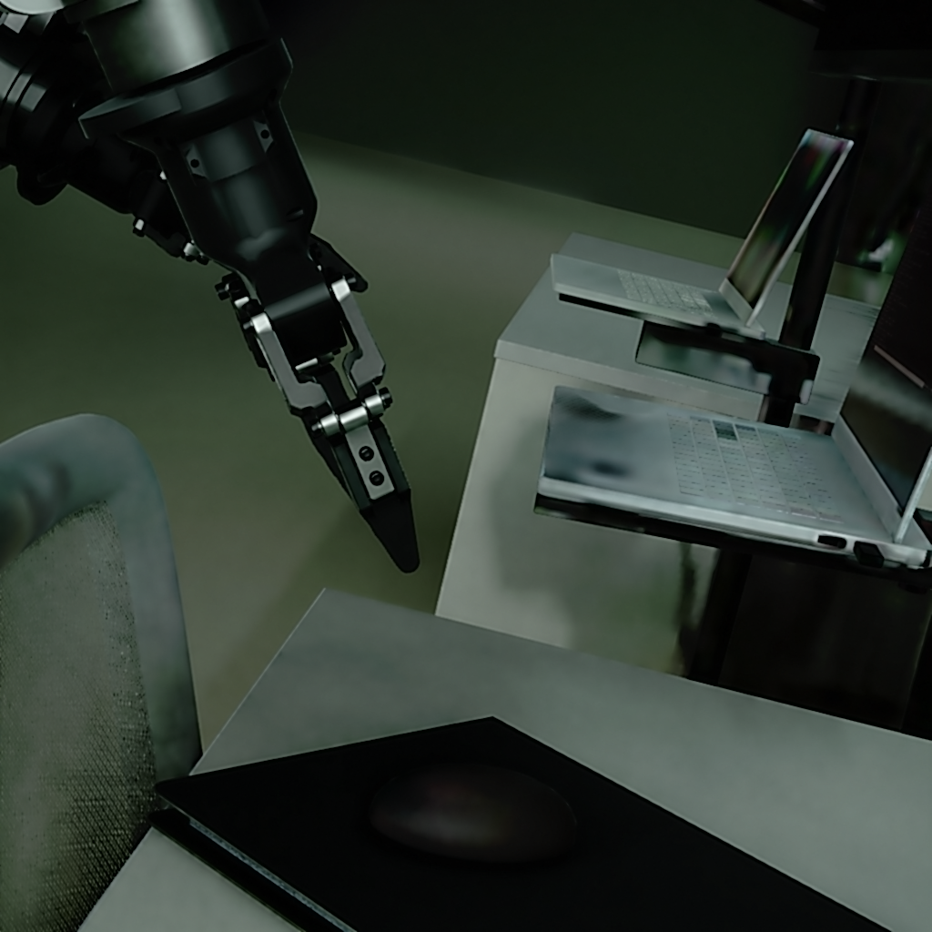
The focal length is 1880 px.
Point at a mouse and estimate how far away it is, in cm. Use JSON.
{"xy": [441, 819], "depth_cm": 82.6}
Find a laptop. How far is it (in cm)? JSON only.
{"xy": [832, 476], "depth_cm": 137.7}
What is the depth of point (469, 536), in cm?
270.6
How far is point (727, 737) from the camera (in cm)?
117.8
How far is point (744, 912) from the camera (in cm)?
84.2
